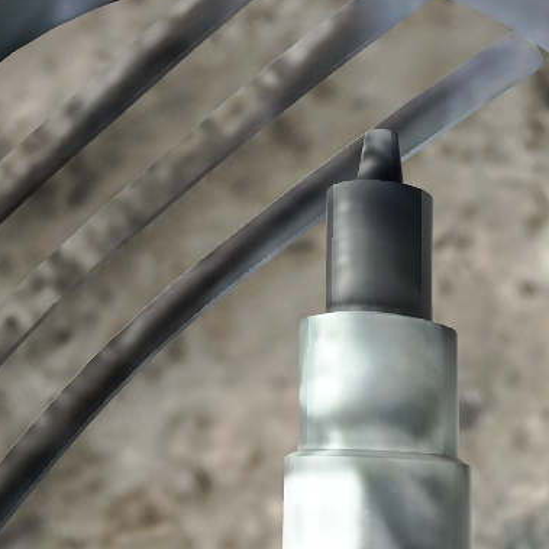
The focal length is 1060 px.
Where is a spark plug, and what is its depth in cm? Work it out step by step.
Pixel: (373, 338)
Opposite edges: (283, 507), (471, 507)
Size in the image = 471 - 283 = 188 px
Physical size ~ 2.1 cm
Distance = focal length * physical size / size in the image = 1060 * 2.1 / 188 = 11.8 cm
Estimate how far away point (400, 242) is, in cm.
12.0
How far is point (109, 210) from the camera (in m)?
0.202
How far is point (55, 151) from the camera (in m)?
0.202
